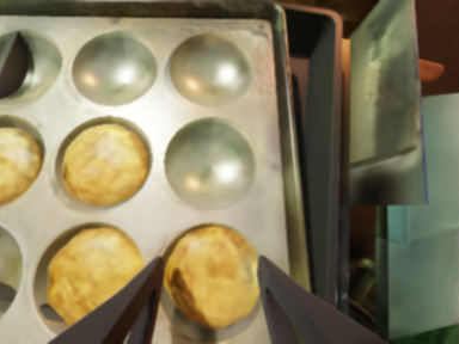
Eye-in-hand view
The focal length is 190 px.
Seen from the wrist camera, the round snack at x=102, y=154 sits off the gripper axis vertically, at 5.3 cm up.
Along its own axes, the gripper should go toward the thin rectangular panel at x=410, y=176 by 13.9 cm right and 3.7 cm up.
In the photo, the round snack at x=102, y=154 is found to the left of the gripper.
The axial distance from the jaws to the round snack at x=102, y=154 is 3.9 cm.
For the arm to point straight at point x=90, y=71, its up/down shift in the gripper's own frame is 10.9 cm up.
Relative to the jaws, the side-to-side position of point x=90, y=71 is 9.3 cm left.
The along-axis distance from the fingertips to the thin rectangular panel at x=410, y=176 works out to 3.9 cm.
